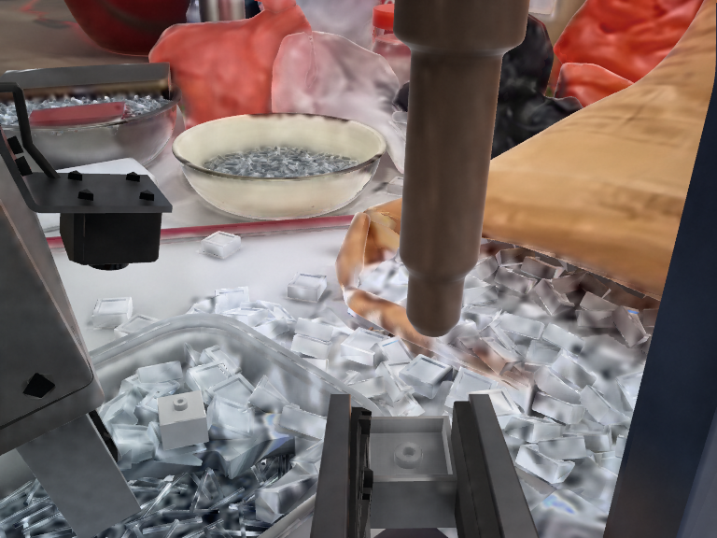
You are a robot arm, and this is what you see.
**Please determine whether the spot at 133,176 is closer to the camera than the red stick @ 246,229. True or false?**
True.

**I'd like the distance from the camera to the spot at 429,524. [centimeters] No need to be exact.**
The camera is 14 cm from the spot at 429,524.

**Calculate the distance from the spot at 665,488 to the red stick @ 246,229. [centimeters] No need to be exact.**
I get 39 cm.

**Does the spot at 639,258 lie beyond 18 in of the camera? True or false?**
False.

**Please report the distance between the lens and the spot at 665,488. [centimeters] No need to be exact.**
The spot at 665,488 sits about 19 cm away.

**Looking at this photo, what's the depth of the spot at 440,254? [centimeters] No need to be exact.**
Roughly 12 cm.

